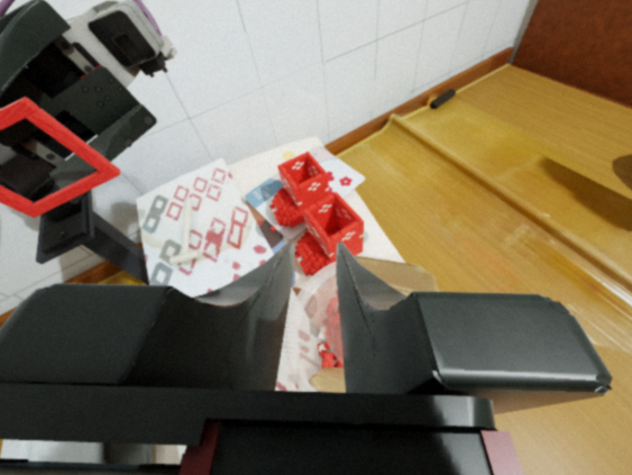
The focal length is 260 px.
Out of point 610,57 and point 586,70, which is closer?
point 610,57

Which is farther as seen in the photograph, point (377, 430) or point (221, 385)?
point (221, 385)

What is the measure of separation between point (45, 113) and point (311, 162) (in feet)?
1.11

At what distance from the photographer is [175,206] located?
563 millimetres

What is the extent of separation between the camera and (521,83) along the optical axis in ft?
3.77

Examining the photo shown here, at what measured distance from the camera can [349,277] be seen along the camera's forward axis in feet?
0.31

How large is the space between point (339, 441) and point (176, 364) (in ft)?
0.08

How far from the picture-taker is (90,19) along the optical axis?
0.22m

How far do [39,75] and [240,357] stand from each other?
293mm

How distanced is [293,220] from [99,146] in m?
0.29

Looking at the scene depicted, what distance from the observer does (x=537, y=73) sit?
1.18 meters

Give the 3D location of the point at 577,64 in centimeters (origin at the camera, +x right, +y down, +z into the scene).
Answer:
(114.8, -77.1, 104.2)

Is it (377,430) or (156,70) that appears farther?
(156,70)

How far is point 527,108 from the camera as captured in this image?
1.05 meters

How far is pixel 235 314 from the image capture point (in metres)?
0.06

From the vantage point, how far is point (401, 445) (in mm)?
28

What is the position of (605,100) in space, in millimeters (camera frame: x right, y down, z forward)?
(1214, -587, 1013)
